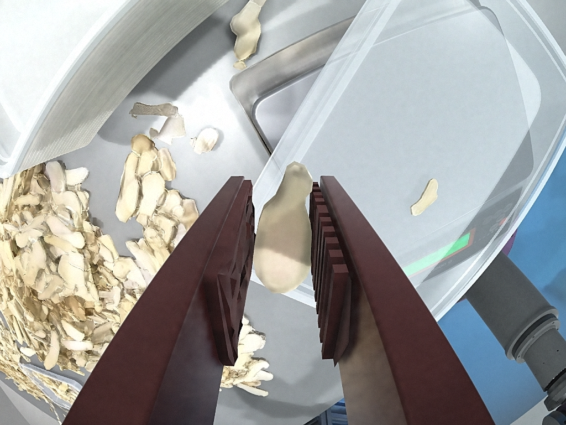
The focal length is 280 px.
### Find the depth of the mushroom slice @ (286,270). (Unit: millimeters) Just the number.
72

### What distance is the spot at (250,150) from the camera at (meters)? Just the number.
0.242

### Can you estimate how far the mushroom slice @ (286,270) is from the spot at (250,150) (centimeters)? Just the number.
18.6

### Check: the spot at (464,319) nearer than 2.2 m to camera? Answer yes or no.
Yes.

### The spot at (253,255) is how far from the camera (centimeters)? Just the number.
7.0

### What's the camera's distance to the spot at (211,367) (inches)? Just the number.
1.4

